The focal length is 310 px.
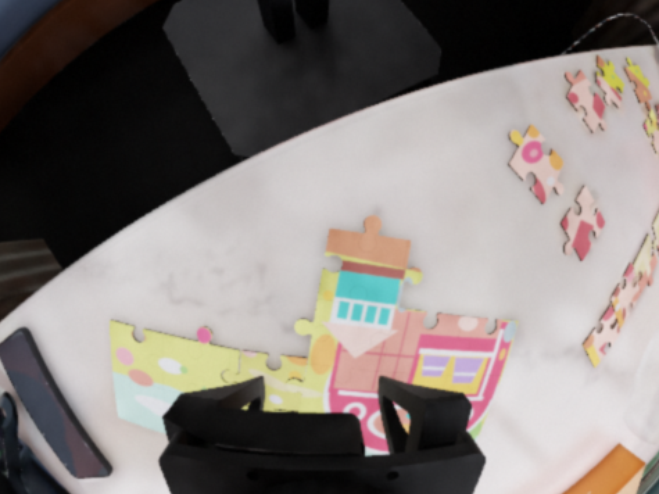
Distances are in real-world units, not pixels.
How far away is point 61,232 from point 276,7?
1.10 m

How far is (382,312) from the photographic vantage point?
0.20 metres

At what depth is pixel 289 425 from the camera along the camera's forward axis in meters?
0.09

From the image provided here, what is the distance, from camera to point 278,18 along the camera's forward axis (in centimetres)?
54.4

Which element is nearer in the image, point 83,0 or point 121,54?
point 83,0

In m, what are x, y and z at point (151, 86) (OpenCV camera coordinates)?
(-0.628, -0.577, 0.871)

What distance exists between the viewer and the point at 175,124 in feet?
2.91

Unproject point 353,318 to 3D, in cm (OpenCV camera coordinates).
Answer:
(1.6, 4.8, 20.2)

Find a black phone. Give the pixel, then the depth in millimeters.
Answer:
(36, 387), 186 millimeters

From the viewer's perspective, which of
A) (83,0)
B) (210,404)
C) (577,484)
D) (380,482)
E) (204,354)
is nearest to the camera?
(380,482)

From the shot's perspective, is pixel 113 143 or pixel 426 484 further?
pixel 113 143

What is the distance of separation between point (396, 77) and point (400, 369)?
0.69 metres

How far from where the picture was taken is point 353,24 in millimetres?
653

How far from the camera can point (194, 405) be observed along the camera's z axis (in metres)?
0.09

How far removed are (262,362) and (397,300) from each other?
0.336ft

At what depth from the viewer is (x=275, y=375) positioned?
0.663 feet

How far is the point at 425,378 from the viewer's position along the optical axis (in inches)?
8.18

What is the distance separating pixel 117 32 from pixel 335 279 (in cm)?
141.4
